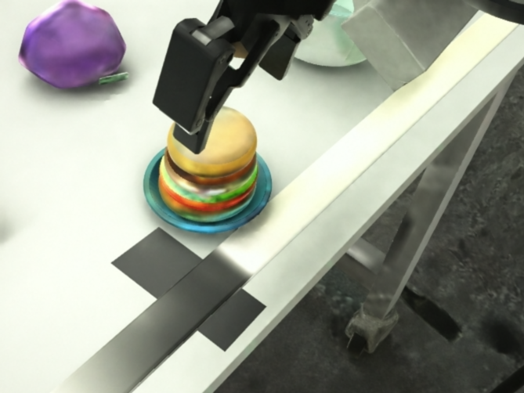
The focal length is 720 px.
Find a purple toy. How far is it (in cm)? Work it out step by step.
Position in the image: (70, 54)
Edge pixels: (20, 47), (123, 39)
Span in the image = √((123 − 20)² + (47 − 39)²) = 103 px
Physical span ≈ 8.2 cm
Distance from the camera = focal length × physical span ÷ span in the image = 720 × 8.2 ÷ 103 = 57.3 cm
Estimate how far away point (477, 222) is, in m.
1.652
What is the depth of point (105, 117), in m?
0.596
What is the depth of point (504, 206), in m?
1.697
